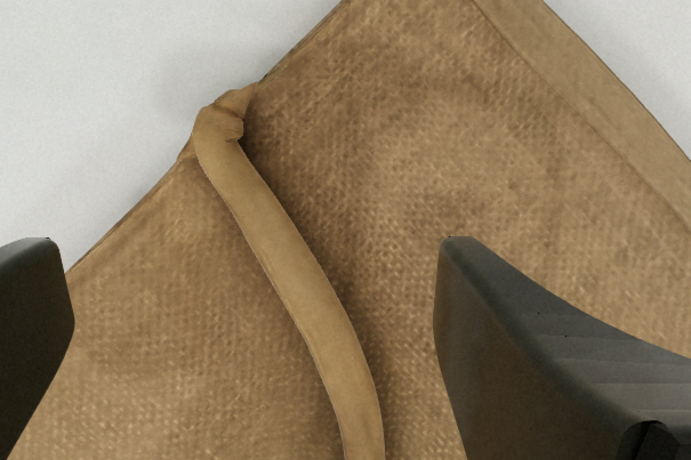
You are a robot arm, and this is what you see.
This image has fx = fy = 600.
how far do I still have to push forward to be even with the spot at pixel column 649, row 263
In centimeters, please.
The spot at pixel column 649, row 263: 7.4cm.

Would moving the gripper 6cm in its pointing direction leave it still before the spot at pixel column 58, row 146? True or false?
true

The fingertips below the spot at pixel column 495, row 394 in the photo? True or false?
False.

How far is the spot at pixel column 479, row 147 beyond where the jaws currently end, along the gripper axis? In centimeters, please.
9.2cm from the fingertips.

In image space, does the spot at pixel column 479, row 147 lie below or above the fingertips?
In the picture, the spot at pixel column 479, row 147 is above the fingertips.

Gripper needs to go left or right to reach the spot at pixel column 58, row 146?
My answer: left.

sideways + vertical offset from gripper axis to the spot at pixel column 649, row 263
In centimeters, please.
Go 12.2cm to the right and 3.8cm down.

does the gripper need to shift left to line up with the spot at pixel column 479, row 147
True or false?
false

